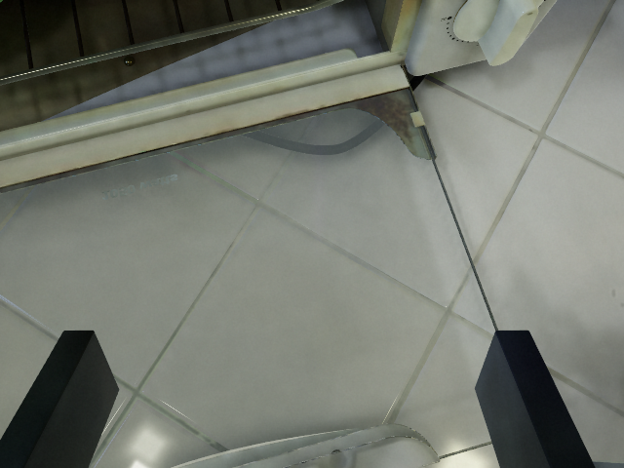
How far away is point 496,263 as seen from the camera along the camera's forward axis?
0.755ft

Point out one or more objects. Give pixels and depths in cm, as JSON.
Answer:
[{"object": "oven rack", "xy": [165, 42], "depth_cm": 18.0}]

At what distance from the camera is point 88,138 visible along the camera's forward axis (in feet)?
0.724

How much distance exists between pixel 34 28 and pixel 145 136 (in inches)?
3.62

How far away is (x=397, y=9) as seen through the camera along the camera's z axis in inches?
7.61

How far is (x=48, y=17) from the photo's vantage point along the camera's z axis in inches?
9.42

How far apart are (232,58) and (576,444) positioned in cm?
21.8

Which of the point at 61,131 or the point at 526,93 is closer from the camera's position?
the point at 61,131

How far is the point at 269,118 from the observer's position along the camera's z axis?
0.218 m

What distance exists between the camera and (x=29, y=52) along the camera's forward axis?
0.600ft

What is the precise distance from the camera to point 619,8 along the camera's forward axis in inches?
10.37

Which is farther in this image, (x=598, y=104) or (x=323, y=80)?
(x=598, y=104)

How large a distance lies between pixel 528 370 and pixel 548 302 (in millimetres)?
157

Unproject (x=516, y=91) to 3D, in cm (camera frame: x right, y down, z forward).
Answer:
(11.5, -8.0, 25.2)

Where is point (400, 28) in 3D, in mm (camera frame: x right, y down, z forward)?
(40, -92, 202)

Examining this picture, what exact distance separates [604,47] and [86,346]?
299 millimetres

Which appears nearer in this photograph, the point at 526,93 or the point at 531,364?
the point at 531,364

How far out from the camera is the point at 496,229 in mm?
234
